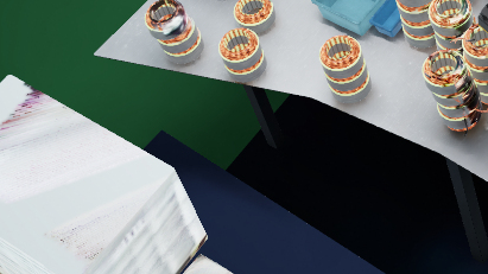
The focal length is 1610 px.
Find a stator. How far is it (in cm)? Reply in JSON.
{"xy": [235, 58], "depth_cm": 433.2}
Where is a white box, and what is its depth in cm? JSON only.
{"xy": [25, 214], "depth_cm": 381.4}
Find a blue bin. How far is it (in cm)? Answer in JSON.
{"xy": [340, 6], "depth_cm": 452.3}
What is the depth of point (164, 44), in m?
4.414
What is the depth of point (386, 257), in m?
4.811
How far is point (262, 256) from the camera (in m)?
4.604
